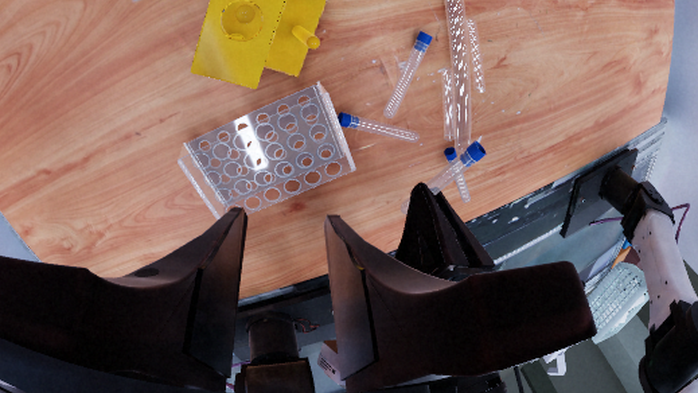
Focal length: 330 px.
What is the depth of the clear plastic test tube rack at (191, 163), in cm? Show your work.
Physical size: about 13.2 cm
Edge pixels: (195, 189), (340, 124)
Size in pixels = sqrt((340 - 195)^2 + (189 - 124)^2) = 159 px
Depth = focal length * physical size / size in pixels = 330 * 13.2 / 159 = 27.4 cm
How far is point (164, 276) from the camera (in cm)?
6.7
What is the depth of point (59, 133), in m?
0.25
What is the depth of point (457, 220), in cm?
22.0
